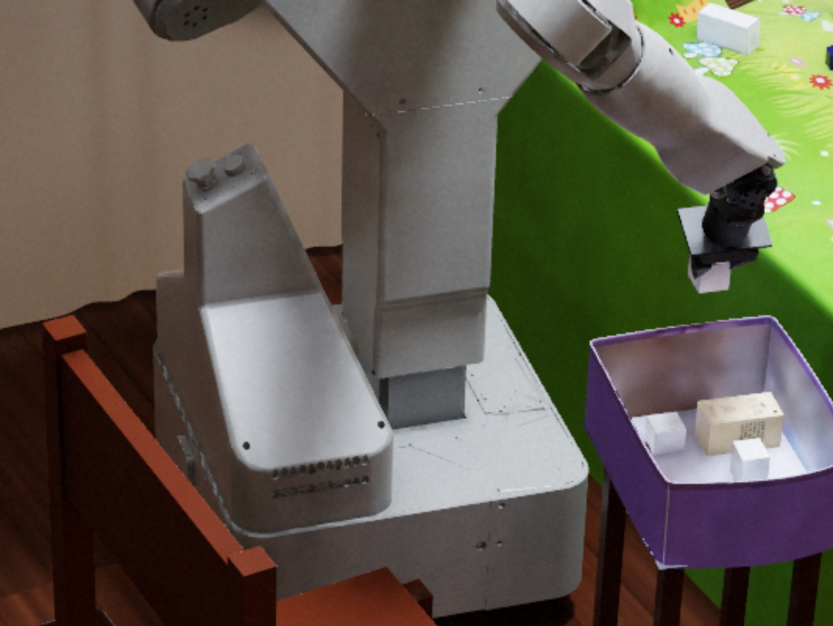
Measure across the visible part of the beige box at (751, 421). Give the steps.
Real size ~ 10.8 cm
Edges: (696, 429), (782, 418)
Size in pixels = sqrt((782 - 696)**2 + (429 - 418)**2) = 87 px
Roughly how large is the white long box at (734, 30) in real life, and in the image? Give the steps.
Real size ~ 9.2 cm
Edges: (697, 19), (759, 39)
Size in pixels = sqrt((759 - 697)**2 + (39 - 19)**2) = 65 px
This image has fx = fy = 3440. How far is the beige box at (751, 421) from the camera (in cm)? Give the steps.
Distance = focal length * real size / size in pixels = 3440 * 10.8 / 87 = 427.0 cm
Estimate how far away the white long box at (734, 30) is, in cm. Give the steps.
Distance = focal length * real size / size in pixels = 3440 * 9.2 / 65 = 486.9 cm
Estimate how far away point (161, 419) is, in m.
4.828
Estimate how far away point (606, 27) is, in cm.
364.5
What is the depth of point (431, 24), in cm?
427.4
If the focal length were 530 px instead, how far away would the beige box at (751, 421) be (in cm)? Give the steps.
Distance = focal length * real size / size in pixels = 530 * 10.8 / 87 = 65.8 cm
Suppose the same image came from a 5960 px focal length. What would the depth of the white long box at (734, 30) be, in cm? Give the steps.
Distance = focal length * real size / size in pixels = 5960 * 9.2 / 65 = 843.6 cm
